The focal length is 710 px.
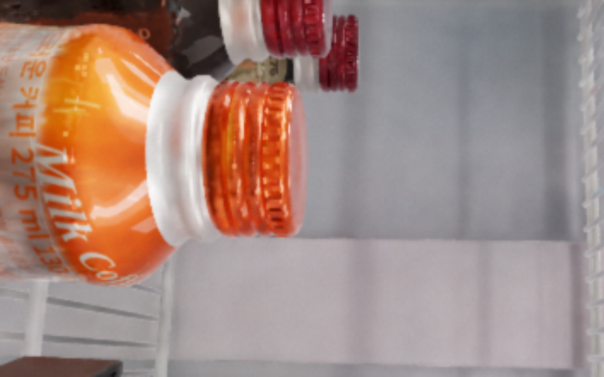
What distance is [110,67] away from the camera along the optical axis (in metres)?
0.160

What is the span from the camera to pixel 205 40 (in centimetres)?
22.8

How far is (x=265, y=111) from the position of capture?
0.162m

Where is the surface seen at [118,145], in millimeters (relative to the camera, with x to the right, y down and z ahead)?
(-39, -9, 157)

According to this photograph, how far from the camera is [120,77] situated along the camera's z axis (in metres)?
0.161

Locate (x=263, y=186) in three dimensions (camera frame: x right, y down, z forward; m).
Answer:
(-0.008, 0.000, 0.160)

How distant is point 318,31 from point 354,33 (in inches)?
4.62

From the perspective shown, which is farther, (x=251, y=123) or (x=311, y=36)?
(x=311, y=36)

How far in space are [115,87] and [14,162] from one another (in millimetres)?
26

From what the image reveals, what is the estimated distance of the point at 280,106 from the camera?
0.163 meters

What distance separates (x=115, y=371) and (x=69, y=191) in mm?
49

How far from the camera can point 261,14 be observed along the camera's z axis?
0.228 metres

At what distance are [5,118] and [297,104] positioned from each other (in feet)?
0.207

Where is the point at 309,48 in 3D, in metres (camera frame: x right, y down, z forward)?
(0.003, -0.045, 0.235)

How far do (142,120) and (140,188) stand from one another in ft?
0.049

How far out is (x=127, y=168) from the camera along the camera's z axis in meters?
0.158

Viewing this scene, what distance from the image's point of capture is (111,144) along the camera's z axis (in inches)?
6.14

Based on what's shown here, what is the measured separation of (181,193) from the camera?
16.2cm
